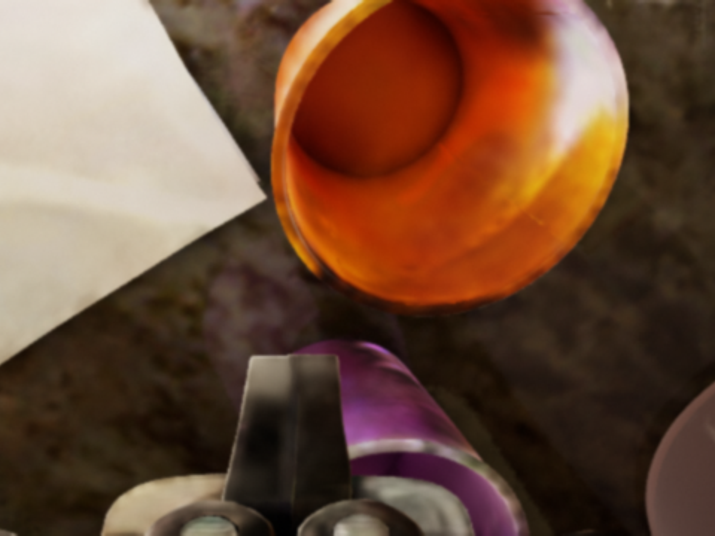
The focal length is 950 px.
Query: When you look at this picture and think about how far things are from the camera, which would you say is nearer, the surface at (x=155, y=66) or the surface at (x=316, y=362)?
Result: The surface at (x=316, y=362)
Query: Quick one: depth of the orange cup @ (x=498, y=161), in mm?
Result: About 263 mm
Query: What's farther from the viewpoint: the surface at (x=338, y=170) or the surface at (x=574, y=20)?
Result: The surface at (x=338, y=170)
